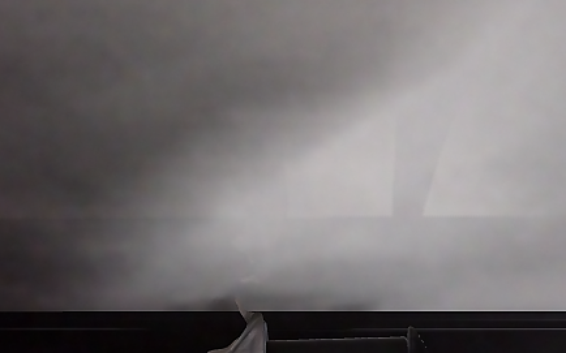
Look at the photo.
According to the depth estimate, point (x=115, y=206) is 6.9 cm from the camera.
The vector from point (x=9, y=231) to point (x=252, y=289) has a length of 5.2 cm.
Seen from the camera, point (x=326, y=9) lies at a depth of 3.2 cm.
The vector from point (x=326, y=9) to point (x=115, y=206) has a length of 5.2 cm.
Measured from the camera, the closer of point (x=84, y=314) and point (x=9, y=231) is point (x=9, y=231).
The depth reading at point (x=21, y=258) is 9.5 cm.
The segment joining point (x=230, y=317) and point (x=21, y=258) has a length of 5.5 cm.
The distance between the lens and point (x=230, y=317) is 12.3 cm.
